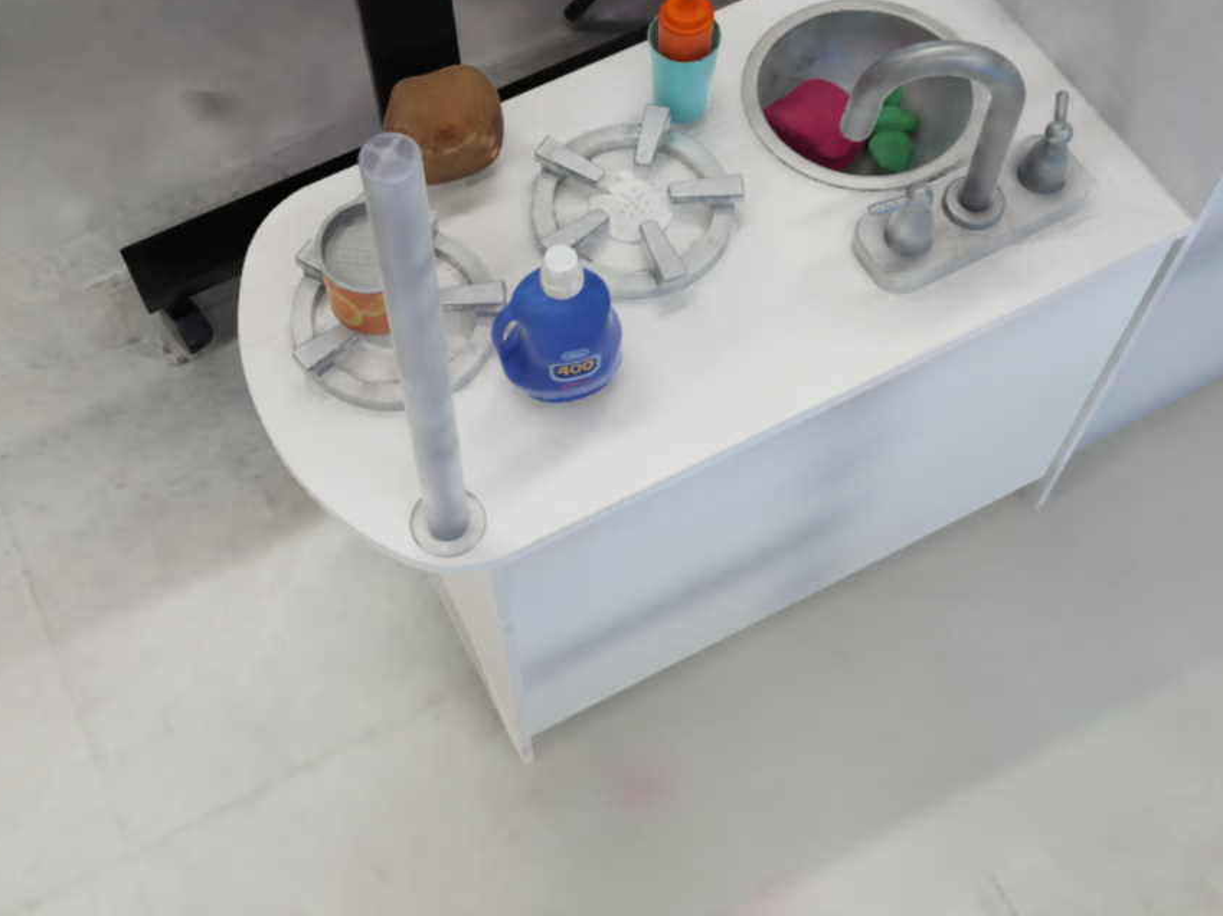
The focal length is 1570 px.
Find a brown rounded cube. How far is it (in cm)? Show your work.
Location: (474, 127)
Edges: (429, 72), (458, 179)
Size in pixels = sqrt((458 - 429)**2 + (179 - 72)**2) = 111 px
Physical size ~ 7.2 cm
Distance = focal length * physical size / size in pixels = 1570 * 7.2 / 111 = 101.8 cm
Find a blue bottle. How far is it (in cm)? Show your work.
Location: (575, 356)
Edges: (498, 357), (616, 312)
Size in pixels = sqrt((616 - 498)**2 + (357 - 312)**2) = 126 px
Physical size ~ 7.4 cm
Distance = focal length * physical size / size in pixels = 1570 * 7.4 / 126 = 92.2 cm
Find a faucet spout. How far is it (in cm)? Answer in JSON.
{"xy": [974, 58], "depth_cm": 87.2}
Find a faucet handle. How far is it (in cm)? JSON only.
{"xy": [1039, 177], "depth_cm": 98.9}
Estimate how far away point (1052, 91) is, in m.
1.059
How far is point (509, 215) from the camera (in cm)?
103.3
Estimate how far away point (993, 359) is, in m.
1.051
